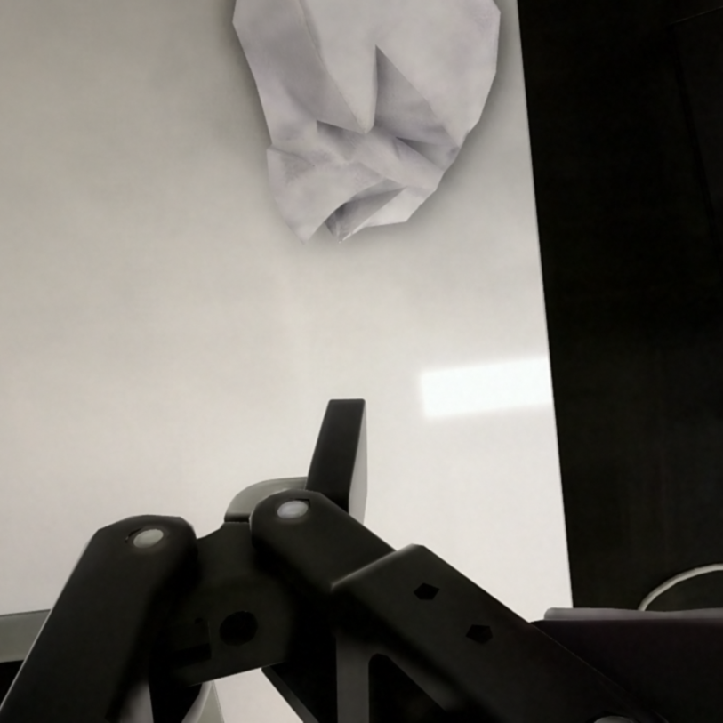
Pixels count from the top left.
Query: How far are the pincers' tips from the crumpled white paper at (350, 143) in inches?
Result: 3.4 inches
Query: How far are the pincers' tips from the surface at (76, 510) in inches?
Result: 7.1 inches
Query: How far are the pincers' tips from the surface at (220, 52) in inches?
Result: 5.5 inches
